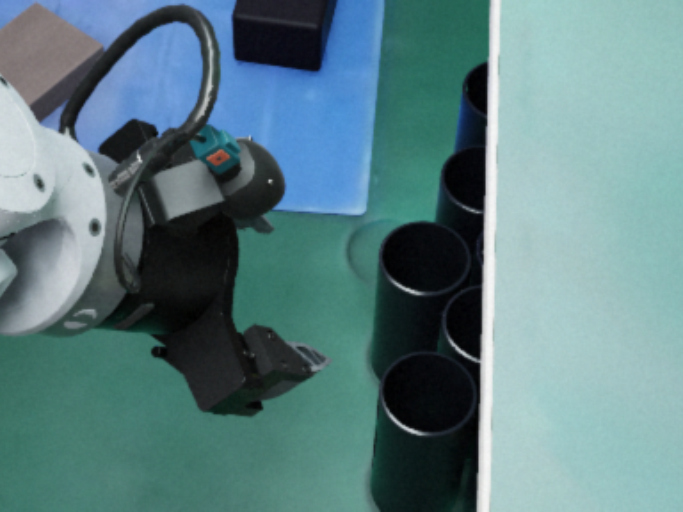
The black tube located at (x=425, y=447) is how far from the camera? Measure in m.
Answer:
0.758 m
Which one is less deep in the scene, pixel (x=290, y=374) or pixel (x=657, y=349)?
Answer:
pixel (x=657, y=349)
How far are pixel (x=54, y=228) and the black tube located at (x=425, y=447) from each other? Measure in m.
Answer:
0.289 m
